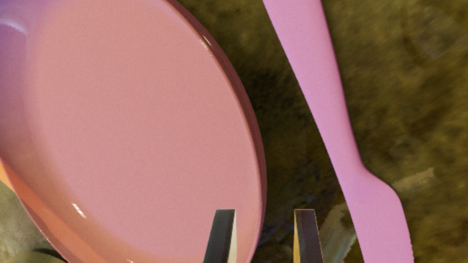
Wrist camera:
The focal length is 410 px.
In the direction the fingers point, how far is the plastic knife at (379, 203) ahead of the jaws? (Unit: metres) 0.014 metres.
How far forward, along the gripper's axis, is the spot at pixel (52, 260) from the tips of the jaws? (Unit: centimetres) 10.3 centimetres.
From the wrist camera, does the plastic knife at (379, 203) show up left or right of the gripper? Right.
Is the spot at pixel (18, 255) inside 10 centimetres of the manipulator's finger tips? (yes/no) No.
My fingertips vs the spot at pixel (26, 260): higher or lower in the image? Higher.
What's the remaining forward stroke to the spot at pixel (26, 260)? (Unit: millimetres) 105 millimetres.
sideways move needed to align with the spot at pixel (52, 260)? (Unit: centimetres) Left 14.8 centimetres.
